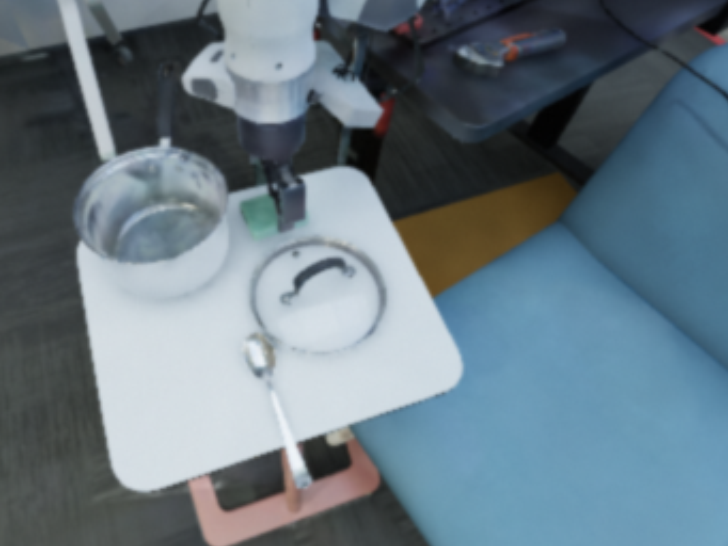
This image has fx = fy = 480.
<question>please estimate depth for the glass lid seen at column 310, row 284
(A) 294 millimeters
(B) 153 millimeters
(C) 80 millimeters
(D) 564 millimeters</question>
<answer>(D)</answer>
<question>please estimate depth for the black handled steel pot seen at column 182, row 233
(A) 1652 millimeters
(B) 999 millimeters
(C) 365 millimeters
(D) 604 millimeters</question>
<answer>(D)</answer>
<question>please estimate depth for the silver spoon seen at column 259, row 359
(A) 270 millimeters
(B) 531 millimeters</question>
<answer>(B)</answer>
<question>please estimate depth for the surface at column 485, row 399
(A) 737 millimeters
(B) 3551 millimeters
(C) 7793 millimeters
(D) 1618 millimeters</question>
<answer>(A)</answer>
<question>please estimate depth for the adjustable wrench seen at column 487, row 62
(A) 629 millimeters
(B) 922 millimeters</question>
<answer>(A)</answer>
